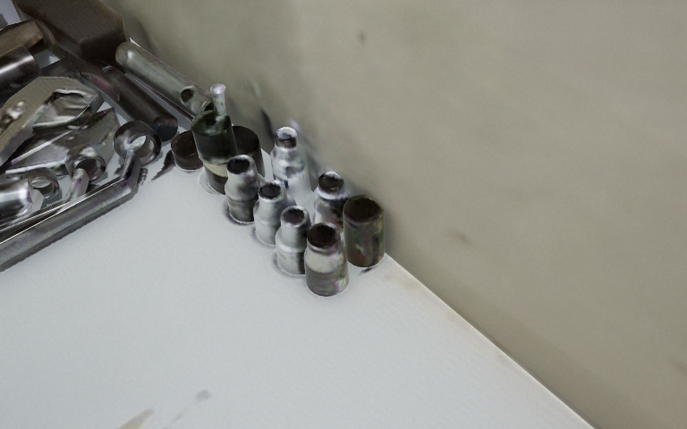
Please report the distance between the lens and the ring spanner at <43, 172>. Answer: 385 mm
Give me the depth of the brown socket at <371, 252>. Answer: 347 mm
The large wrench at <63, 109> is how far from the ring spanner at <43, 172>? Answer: 53 mm
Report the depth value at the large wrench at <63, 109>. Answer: 417 mm
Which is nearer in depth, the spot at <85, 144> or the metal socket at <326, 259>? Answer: The metal socket at <326, 259>
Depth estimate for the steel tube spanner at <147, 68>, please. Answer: 433 mm
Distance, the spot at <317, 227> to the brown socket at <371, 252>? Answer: 38 mm
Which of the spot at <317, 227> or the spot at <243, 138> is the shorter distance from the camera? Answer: The spot at <317, 227>
